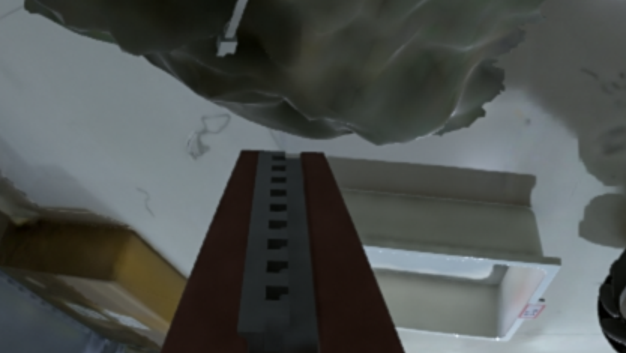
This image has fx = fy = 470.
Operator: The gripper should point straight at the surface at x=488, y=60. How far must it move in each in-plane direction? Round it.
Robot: right: 4 inches, then up: 0 inches
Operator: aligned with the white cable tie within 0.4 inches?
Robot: no
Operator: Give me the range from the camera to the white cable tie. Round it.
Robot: roughly 6 inches
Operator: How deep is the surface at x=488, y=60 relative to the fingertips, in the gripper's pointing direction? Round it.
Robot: roughly 7 inches
